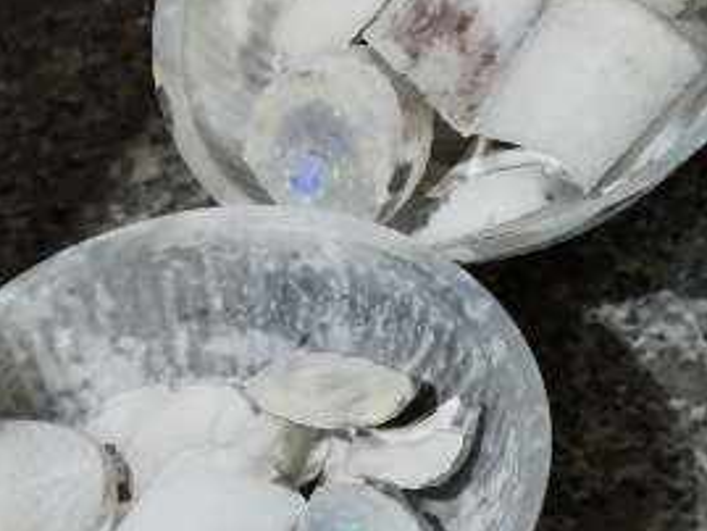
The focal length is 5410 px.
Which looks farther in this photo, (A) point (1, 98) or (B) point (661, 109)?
(A) point (1, 98)

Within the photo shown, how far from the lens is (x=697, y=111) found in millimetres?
1429

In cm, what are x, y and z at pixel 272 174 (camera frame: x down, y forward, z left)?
(-2.4, 141.0, 2.1)

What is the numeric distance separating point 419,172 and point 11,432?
0.129m

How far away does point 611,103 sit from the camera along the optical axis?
1390 millimetres

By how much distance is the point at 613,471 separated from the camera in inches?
54.61

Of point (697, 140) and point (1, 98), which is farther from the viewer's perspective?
point (1, 98)

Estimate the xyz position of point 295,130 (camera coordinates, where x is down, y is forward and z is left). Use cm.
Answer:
(-3.5, 140.5, 1.5)

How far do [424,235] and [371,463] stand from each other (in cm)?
8.0

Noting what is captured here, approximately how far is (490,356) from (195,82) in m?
0.140

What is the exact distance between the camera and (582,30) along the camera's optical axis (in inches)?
55.23

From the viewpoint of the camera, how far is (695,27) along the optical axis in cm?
140.7

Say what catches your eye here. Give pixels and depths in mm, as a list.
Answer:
- glittery whitish disc [371,122]: 1394 mm
- stained white chunk [421,30]: 1418 mm
- white jagged fragment [61,487]: 1344 mm

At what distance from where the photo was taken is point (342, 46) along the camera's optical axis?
142.9cm

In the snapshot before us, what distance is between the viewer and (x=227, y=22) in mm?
1463

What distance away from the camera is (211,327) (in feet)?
4.569

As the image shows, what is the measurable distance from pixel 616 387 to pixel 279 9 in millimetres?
152
